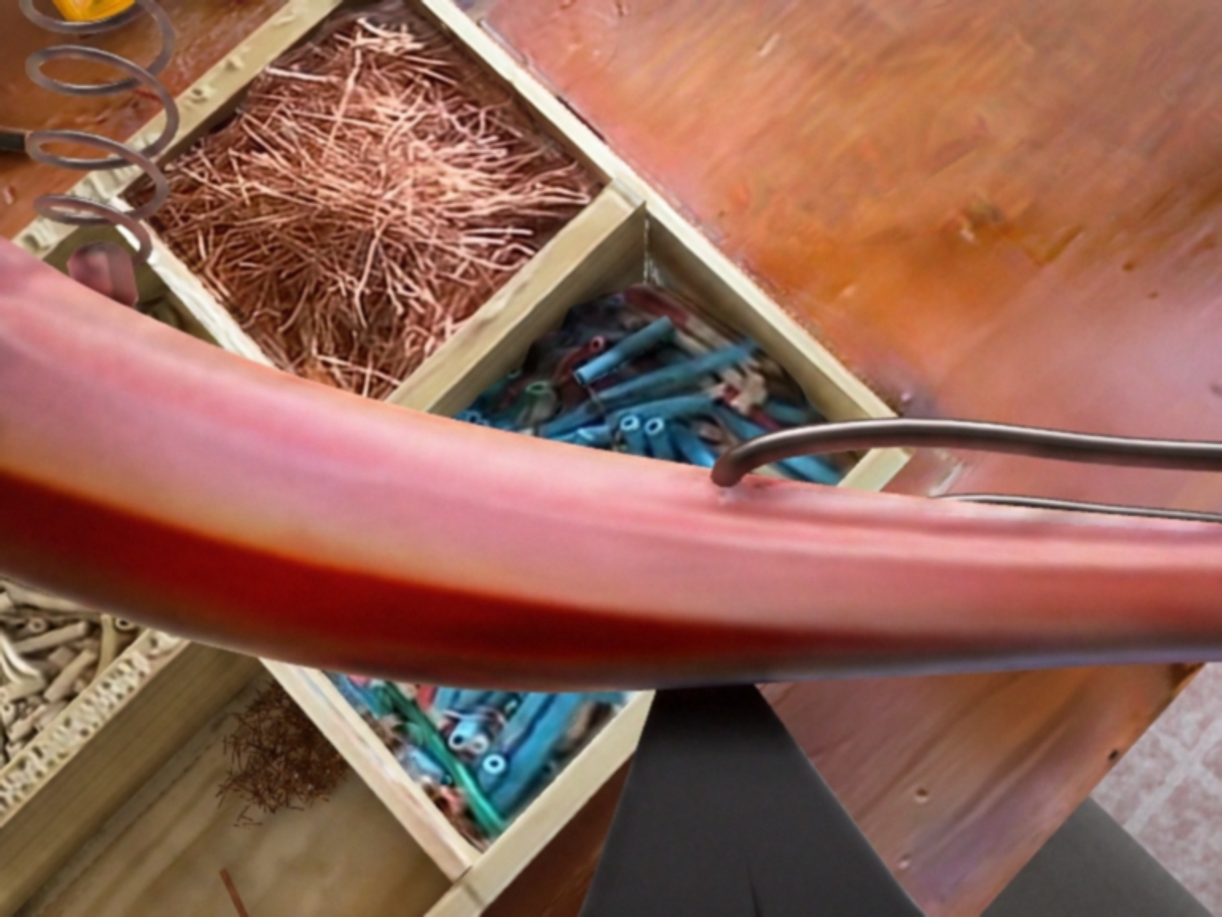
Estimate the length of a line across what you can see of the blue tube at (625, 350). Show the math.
True size ≈ 1.9 cm
Endpoints: (579, 379), (671, 322)
Size in pixels = √((671 - 579)² + (379 - 322)²) = 108 px
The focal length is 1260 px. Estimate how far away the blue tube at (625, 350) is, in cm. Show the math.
Depth = focal length × true size / size in pixels = 1260 × 1.9 / 108 = 22.2 cm
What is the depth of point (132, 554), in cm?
7.2
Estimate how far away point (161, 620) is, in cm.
7.3
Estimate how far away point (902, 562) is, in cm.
7.1
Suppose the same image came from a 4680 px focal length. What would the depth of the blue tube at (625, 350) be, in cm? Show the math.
Depth = focal length × true size / size in pixels = 4680 × 1.9 / 108 = 82.3 cm
